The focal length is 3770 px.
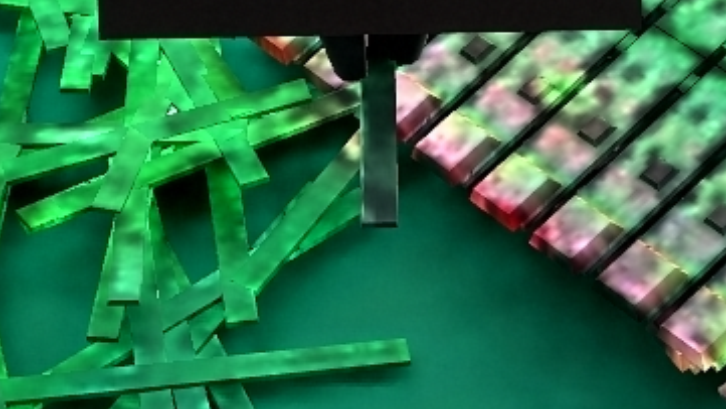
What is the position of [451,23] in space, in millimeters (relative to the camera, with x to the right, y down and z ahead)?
(7, -14, 292)

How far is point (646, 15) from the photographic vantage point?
0.478m

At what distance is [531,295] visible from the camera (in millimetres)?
469

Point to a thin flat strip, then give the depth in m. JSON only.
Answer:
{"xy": [381, 138], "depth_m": 0.418}

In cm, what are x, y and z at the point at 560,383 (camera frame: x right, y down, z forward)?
(2.4, 2.2, 45.8)

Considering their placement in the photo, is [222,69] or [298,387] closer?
[298,387]

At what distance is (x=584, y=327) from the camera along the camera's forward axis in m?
0.465

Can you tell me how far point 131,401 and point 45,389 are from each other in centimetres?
1.1

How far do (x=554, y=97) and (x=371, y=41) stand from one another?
5.2 cm

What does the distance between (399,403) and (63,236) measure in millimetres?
52

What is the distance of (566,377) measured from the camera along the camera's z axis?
1.505 feet

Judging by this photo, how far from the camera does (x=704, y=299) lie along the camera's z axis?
44.4cm

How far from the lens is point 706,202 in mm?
455

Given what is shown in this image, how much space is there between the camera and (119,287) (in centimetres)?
46.0

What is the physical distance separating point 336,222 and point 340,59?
5.7cm

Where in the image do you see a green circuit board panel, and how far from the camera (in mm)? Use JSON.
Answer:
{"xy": [632, 200], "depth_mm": 460}

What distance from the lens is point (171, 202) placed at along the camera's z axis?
48.2cm
